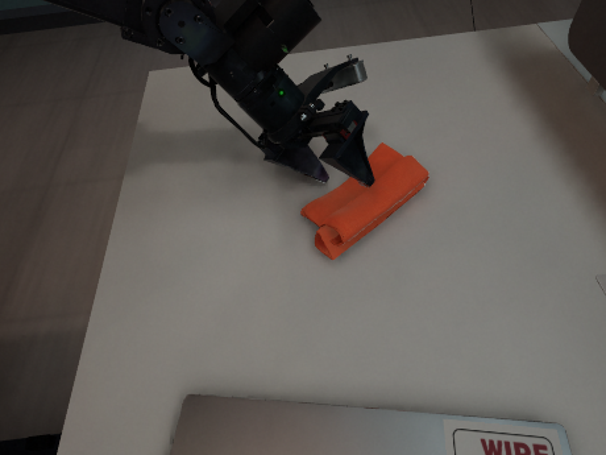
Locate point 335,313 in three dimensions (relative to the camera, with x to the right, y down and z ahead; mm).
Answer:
(34, 90, 417)

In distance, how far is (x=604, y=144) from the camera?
52.7 cm

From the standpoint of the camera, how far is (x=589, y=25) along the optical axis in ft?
1.884

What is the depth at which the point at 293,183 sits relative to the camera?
53.0 cm

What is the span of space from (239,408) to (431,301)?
0.219 metres

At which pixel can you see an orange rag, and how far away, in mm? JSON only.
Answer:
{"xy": [391, 191], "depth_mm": 464}

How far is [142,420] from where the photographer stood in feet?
1.213

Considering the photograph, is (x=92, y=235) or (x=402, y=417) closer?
(x=402, y=417)

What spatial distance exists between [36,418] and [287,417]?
1.113m

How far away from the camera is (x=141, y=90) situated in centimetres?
199.9

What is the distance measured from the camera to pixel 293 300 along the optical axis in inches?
16.91

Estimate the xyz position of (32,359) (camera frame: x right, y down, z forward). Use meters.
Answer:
(-0.819, 0.399, 1.204)

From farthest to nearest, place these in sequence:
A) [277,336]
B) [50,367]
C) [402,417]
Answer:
[50,367] → [277,336] → [402,417]

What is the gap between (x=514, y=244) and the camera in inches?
17.62

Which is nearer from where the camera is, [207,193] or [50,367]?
[207,193]

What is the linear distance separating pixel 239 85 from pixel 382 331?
280mm

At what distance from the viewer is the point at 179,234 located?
0.496m

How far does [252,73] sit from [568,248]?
38.8 cm
